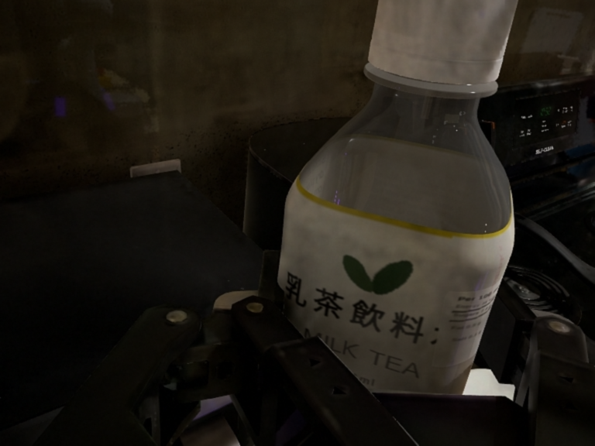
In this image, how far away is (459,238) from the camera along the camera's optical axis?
106 mm

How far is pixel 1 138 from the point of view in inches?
20.05

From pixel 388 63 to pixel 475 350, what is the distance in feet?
0.251

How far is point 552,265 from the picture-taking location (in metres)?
0.885

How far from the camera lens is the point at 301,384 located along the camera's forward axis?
86 millimetres

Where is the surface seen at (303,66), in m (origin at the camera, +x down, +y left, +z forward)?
(-0.228, -0.008, 0.694)

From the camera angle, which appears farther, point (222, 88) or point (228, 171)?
point (228, 171)

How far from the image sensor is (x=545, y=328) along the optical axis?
0.390ft

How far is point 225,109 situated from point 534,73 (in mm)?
773

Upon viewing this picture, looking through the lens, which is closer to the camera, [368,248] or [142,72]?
[368,248]

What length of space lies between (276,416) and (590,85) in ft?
3.723

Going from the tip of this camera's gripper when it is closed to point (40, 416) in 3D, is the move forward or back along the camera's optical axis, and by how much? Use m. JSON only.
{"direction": "forward", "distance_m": 0.098}

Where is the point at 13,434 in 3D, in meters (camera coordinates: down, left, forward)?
(0.114, 0.153, 0.257)

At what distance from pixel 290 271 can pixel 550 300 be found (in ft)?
2.513

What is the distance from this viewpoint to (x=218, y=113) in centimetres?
64.7

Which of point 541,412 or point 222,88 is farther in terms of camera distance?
point 222,88

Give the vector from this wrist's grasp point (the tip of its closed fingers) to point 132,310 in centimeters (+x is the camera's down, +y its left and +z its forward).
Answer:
(4.5, 14.8, 17.8)

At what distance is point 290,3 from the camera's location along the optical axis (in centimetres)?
63.6

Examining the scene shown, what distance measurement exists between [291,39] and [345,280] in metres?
0.608

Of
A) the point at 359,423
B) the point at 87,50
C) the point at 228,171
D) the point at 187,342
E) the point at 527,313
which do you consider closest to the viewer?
the point at 359,423

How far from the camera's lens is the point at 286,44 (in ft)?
2.169

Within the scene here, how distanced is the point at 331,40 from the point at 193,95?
0.758 feet

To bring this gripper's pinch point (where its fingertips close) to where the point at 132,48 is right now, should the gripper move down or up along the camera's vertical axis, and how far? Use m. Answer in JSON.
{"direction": "up", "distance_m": 0.219}

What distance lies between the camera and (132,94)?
568mm

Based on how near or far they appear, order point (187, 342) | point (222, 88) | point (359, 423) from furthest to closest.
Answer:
1. point (222, 88)
2. point (187, 342)
3. point (359, 423)

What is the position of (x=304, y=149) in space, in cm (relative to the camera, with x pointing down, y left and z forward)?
(-9.5, -0.8, 61.1)

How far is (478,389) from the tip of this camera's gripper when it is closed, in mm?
283
